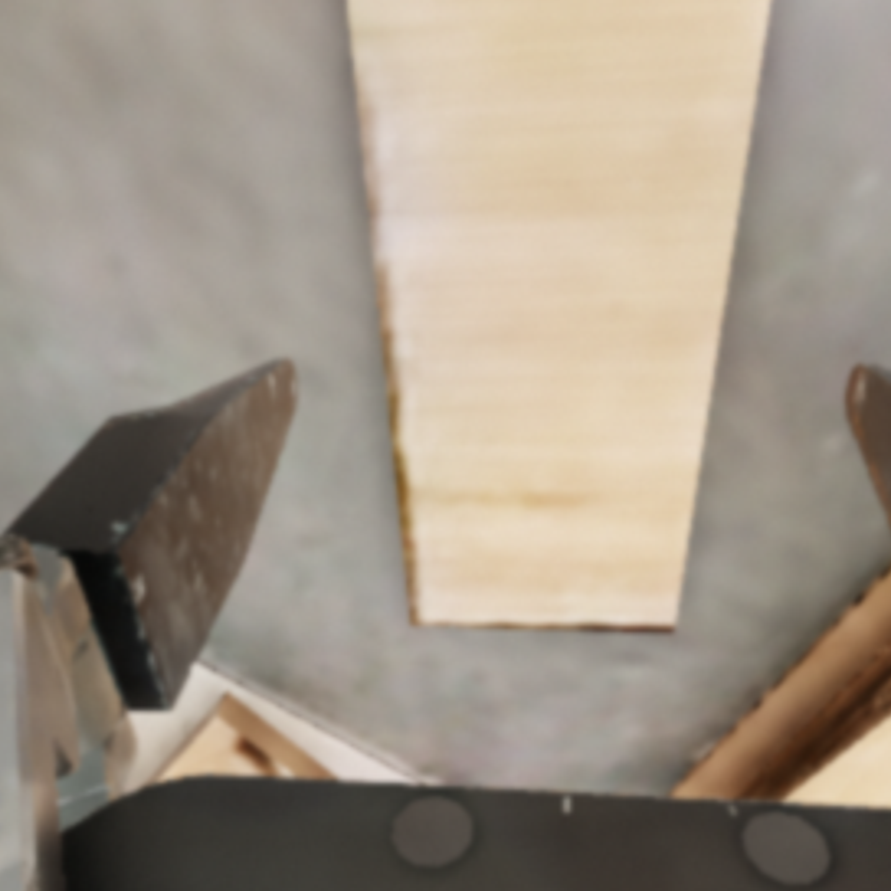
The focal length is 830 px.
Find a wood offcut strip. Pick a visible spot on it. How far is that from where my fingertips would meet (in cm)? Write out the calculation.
Where the fingertips would meet: pixel (566, 363), depth ~ 13.0 cm
Wood offcut strip: pixel (548, 309), depth ~ 15.1 cm
Forward = object depth - fingertip depth = 15.1 - 13.0 = 2.1 cm
Right of the fingertips ~ -0.1 cm
Down from the fingertips ~ -1.5 cm
Straight-line distance = sqrt(forward**2 + right**2 + down**2) = sqrt(2.1**2 + (-0.1)**2 + (-1.5)**2) = 2.6 cm
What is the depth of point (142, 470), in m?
0.09
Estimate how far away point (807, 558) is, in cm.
18.5
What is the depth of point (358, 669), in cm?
21.3
